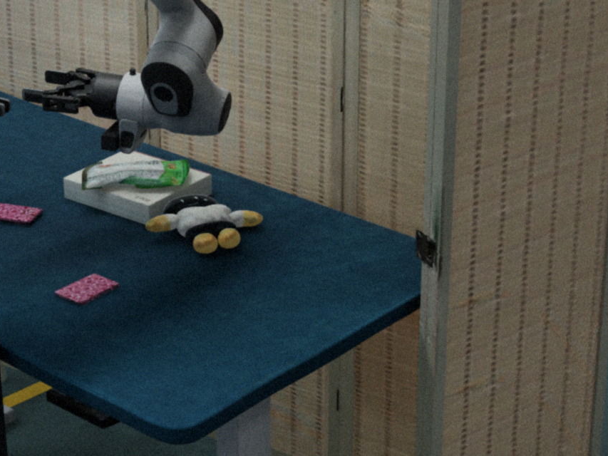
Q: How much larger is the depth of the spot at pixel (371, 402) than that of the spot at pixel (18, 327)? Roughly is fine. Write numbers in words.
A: Seventy-four centimetres.
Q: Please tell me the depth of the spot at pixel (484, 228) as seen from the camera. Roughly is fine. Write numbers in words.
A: Two hundred fifty-nine centimetres.
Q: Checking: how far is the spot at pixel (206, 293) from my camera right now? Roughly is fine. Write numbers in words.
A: Two hundred fifty-eight centimetres.
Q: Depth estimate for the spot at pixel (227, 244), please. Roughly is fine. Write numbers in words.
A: Two hundred seventy-one centimetres.
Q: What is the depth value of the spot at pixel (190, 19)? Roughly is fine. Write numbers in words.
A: Two hundred sixty centimetres.
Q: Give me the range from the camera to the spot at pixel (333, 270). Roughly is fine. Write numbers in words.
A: Two hundred sixty-six centimetres.
